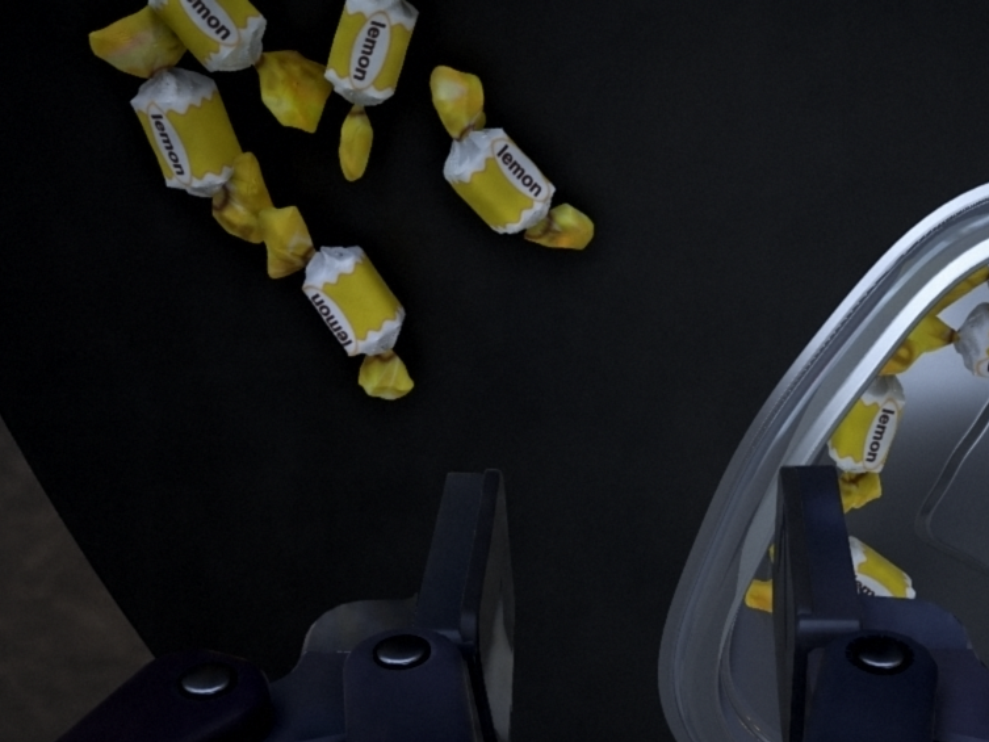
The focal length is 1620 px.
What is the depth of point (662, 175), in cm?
36.6
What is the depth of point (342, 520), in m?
0.403
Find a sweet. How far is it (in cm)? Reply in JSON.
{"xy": [340, 297], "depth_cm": 36.4}
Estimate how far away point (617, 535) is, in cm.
40.6
